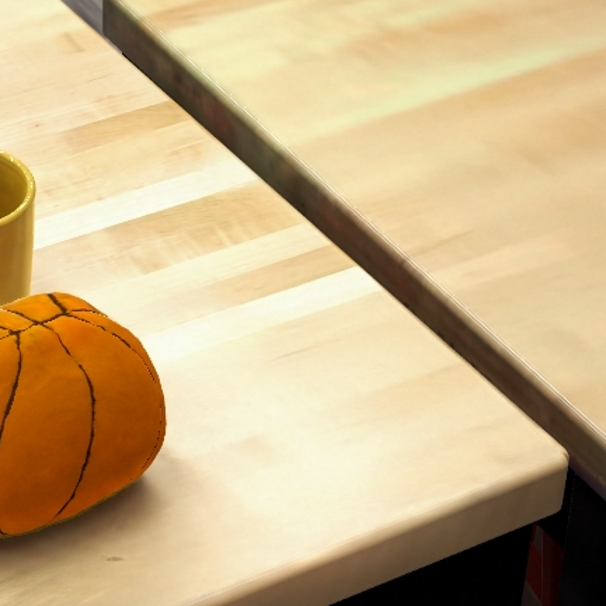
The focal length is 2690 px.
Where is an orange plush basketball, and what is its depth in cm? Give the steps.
Location: (11, 414)
Endpoints: (0, 303), (55, 524)
Apparent size = √((55 - 0)² + (524 - 303)²) = 228 px
Actual size ≈ 11.6 cm
Depth = focal length · actual size / apparent size = 2690 · 11.6 / 228 = 136.9 cm
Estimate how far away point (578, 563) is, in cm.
154.7
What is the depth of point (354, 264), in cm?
159.5
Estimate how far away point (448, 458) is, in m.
1.452
